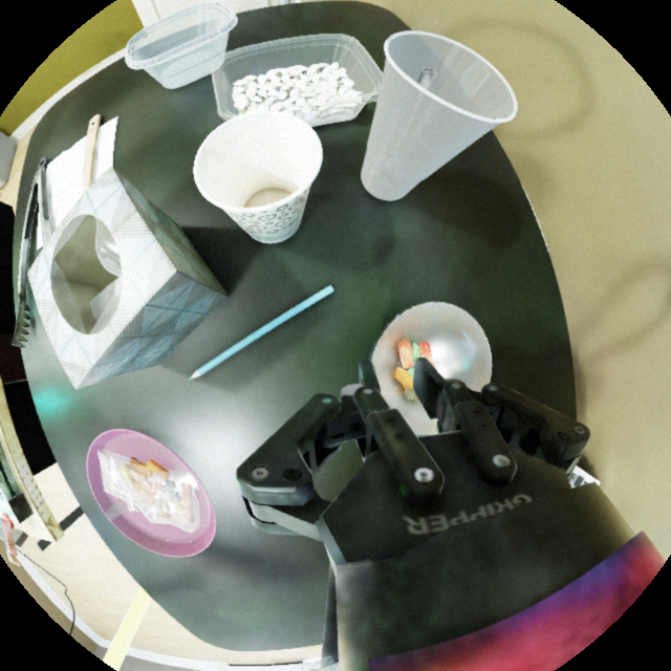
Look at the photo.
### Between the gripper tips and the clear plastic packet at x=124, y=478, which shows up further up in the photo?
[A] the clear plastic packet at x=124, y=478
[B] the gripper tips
B

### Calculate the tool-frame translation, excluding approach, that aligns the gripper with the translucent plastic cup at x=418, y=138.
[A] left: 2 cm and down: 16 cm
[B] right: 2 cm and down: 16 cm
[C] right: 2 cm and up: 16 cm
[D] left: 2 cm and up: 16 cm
C

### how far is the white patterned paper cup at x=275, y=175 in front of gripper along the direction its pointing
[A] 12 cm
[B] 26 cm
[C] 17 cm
A

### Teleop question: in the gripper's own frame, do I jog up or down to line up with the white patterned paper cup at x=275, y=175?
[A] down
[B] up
B

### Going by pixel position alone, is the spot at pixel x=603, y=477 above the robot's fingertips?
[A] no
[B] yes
A

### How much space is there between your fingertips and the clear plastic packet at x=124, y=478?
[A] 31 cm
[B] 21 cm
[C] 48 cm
A

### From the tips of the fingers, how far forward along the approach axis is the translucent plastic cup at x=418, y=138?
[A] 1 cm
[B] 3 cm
B

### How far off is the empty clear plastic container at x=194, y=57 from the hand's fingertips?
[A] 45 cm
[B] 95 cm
A

